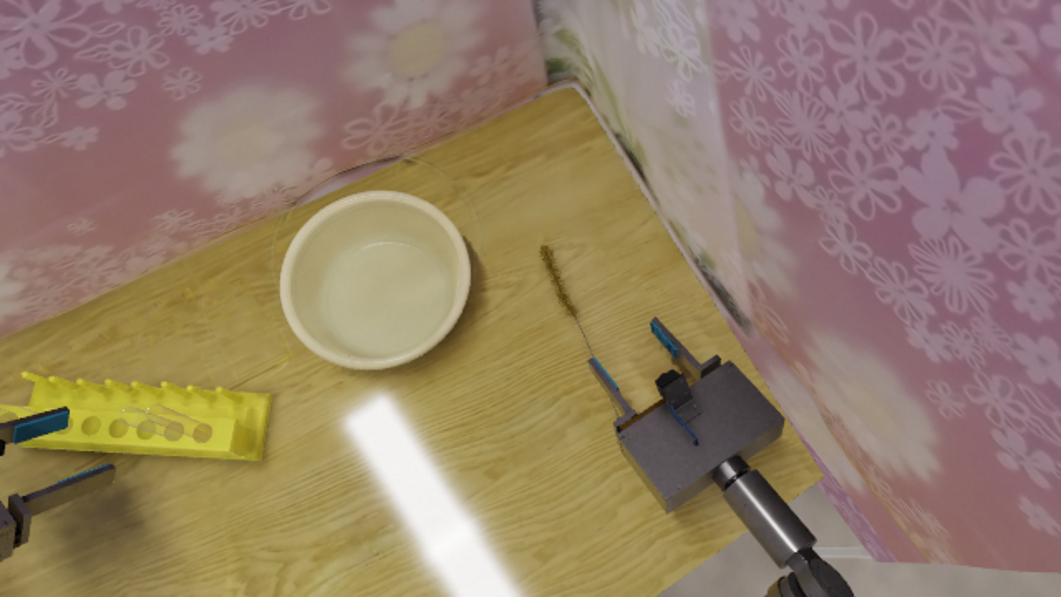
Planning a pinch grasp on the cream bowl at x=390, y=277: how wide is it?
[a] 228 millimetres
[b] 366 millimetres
a
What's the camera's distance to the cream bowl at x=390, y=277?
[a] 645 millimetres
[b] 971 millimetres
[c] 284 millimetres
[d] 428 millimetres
b
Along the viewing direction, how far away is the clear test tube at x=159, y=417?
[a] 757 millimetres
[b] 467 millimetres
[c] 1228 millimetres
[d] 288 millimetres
a
